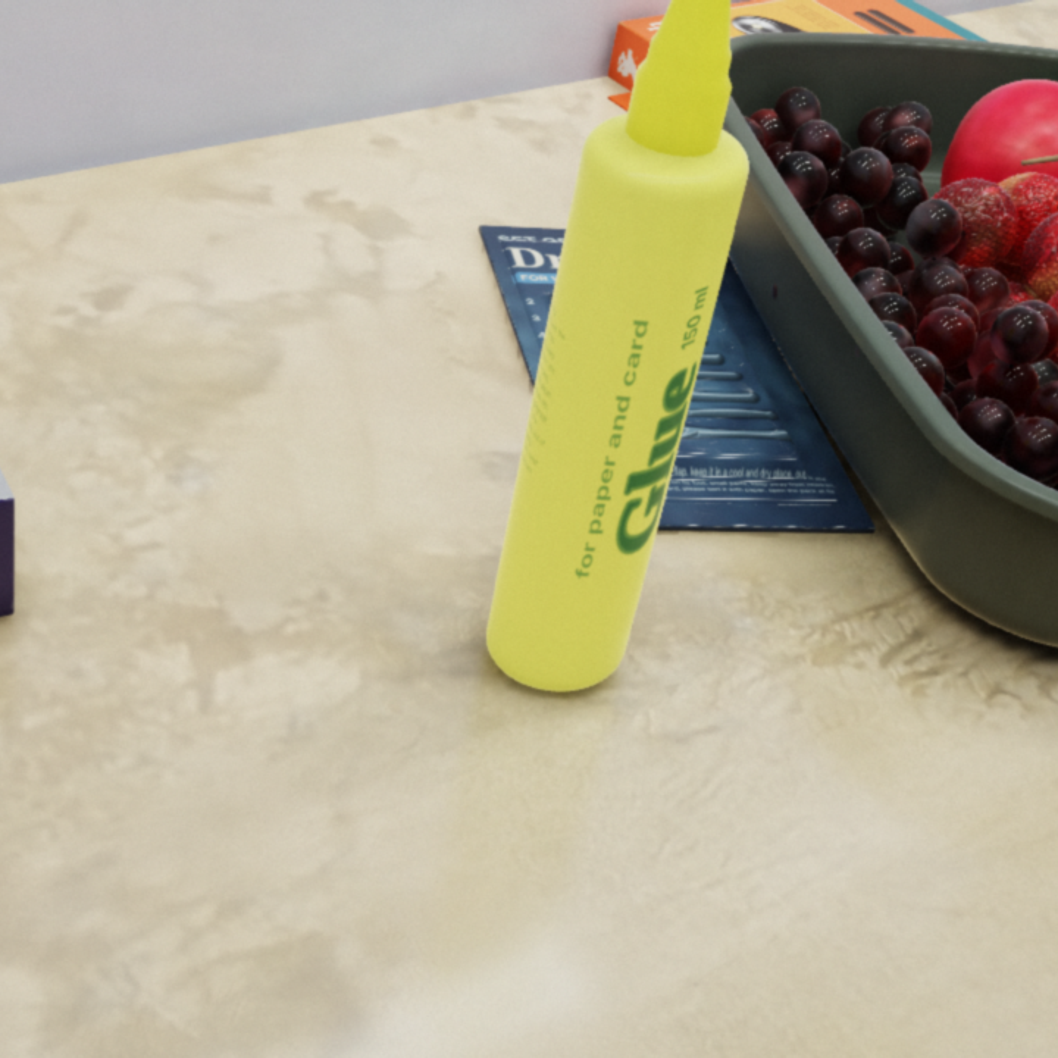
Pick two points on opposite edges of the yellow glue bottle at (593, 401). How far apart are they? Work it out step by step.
Physical span ≈ 4.1 cm
Endpoints: (533, 389), (684, 420)
Apparent span = √((684 − 533)² + (420 − 389)²) = 154 px
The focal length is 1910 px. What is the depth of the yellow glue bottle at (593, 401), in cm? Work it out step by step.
Depth = focal length × physical span / apparent span = 1910 × 4.1 / 154 = 50.9 cm
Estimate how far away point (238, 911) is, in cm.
47.7
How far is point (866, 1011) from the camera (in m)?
0.478
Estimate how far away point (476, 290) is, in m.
0.740
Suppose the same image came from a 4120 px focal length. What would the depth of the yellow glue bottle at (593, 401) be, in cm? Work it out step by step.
Depth = focal length × physical span / apparent span = 4120 × 4.1 / 154 = 109.7 cm
